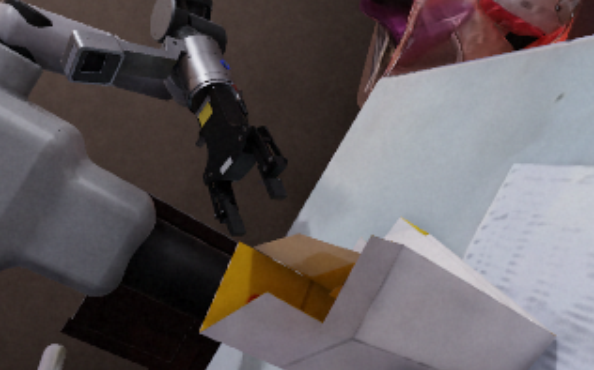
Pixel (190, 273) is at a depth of 28 inches.
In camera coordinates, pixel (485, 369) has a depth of 9 inches.
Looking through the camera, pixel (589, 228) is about 11 inches away.
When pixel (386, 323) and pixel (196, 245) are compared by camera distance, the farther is pixel (196, 245).
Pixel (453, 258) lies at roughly 13 inches from the camera.
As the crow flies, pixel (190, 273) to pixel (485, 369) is 22 inches.
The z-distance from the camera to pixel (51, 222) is 24 inches.
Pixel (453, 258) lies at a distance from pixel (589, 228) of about 4 inches.
